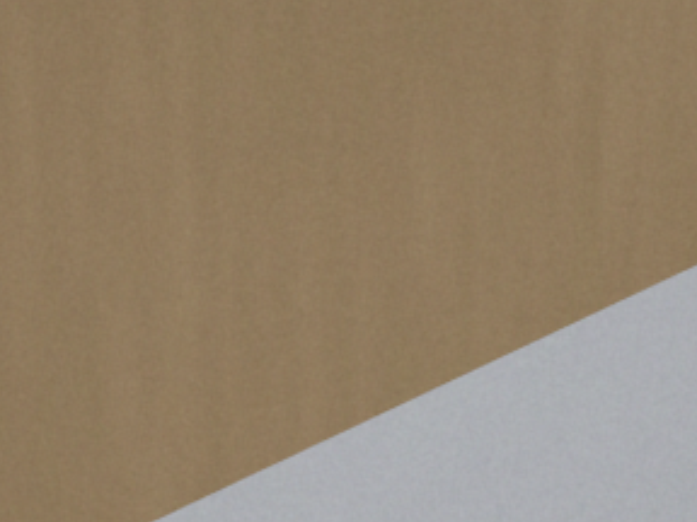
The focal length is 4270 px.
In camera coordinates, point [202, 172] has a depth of 41.5cm.
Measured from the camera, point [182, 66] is 40.6cm away.
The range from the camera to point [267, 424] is 44.0cm.
